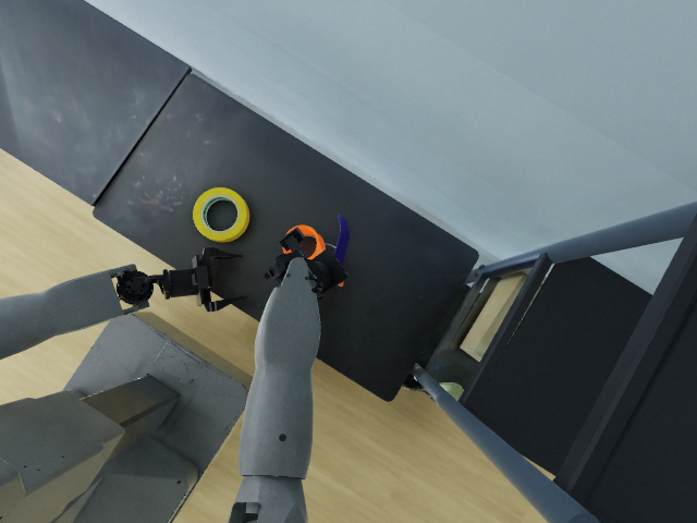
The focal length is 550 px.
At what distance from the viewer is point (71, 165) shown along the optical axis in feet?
4.06

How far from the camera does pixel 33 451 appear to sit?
0.92m

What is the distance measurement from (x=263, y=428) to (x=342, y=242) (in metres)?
0.47

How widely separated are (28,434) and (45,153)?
0.62 m

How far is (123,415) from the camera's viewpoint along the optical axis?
1299 mm

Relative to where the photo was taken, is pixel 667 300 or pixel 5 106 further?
pixel 5 106

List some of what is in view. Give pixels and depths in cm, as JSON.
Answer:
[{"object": "yellow tape roll", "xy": [239, 202], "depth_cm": 120.6}]

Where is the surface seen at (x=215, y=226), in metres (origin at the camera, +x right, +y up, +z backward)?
(-0.301, 0.080, -1.239)

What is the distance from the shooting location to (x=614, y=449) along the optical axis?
0.42 m

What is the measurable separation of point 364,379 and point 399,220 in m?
0.37

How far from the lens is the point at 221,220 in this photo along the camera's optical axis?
1.24 m

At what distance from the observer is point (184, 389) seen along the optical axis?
1686mm

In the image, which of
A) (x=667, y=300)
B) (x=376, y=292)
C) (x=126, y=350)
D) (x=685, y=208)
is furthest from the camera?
(x=126, y=350)

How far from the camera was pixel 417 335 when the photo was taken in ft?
4.01

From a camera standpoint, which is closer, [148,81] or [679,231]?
[679,231]

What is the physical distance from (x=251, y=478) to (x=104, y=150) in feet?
2.77

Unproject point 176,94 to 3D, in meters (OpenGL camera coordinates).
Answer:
(-0.394, 0.384, -1.263)

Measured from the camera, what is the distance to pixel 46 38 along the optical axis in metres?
1.26
